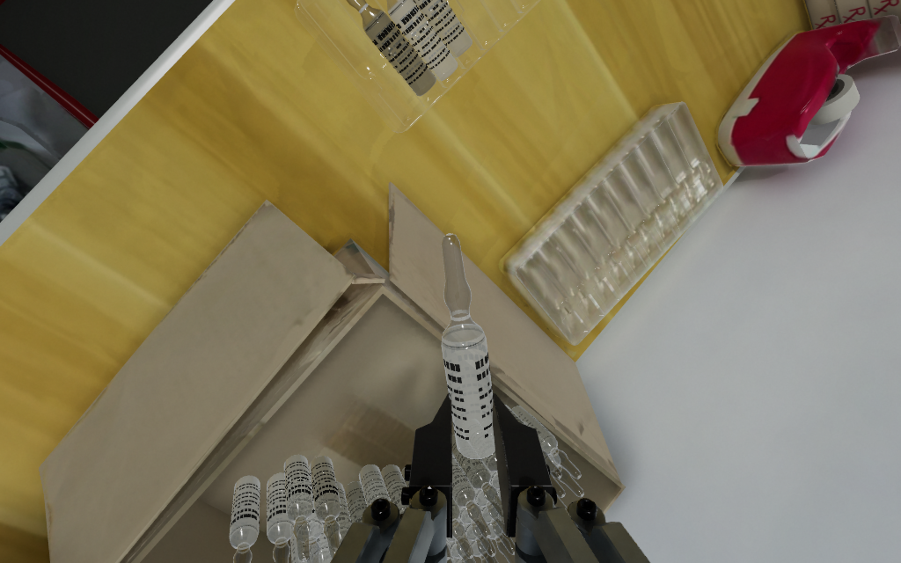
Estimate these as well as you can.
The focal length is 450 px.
<question>Tool tip moves 40 centimetres along its heading. Still short of the tape dispenser seen at 785,109 afterwards? Return a boolean.</question>
<answer>False</answer>
<question>how far to the plastic vial tray seen at 652,201 from gripper tips in each direction</question>
<answer>Right 16.7 centimetres, up 4.7 centimetres and forward 22.6 centimetres.</answer>
<question>How far to the left or right of where the gripper is pointing is the tape dispenser seen at 785,109?</question>
<answer>Right 27.4 centimetres.</answer>
